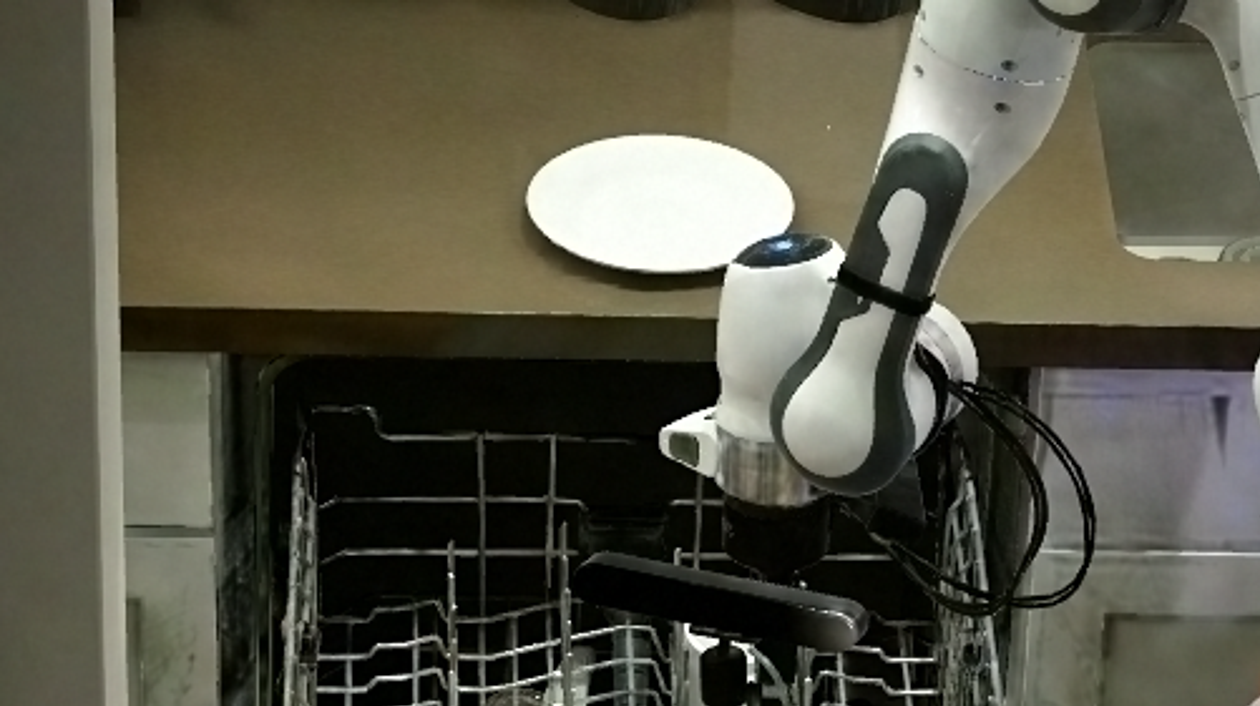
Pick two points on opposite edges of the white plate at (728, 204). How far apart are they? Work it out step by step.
Real size: about 20.2 cm
Edges: (528, 204), (794, 204)
Size in the image = 794 - 528 = 266 px
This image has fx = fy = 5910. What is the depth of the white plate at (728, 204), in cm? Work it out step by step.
Depth = focal length * real size / size in the image = 5910 * 20.2 / 266 = 448.8 cm
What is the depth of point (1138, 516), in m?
4.519
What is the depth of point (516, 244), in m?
4.453
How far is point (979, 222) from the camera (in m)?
4.521
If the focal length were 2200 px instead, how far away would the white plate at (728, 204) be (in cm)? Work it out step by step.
Depth = focal length * real size / size in the image = 2200 * 20.2 / 266 = 167.1 cm
